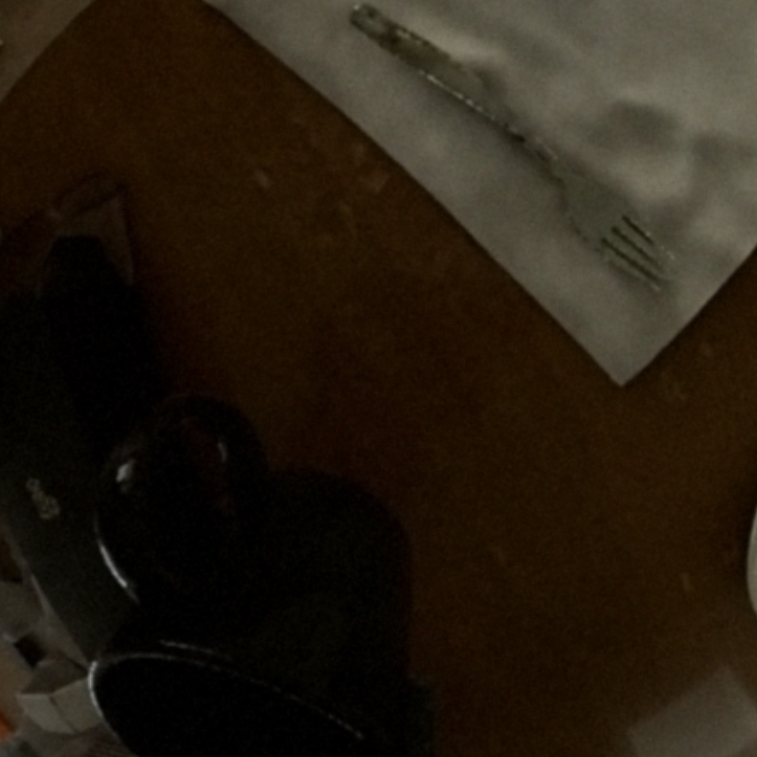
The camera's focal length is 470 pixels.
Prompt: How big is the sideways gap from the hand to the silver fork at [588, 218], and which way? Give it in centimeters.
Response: Looks like 7.6 centimeters right.

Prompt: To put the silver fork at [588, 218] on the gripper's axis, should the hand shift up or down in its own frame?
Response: It's up.

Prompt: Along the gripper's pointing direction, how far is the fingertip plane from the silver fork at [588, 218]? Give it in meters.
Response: 0.114 meters more.

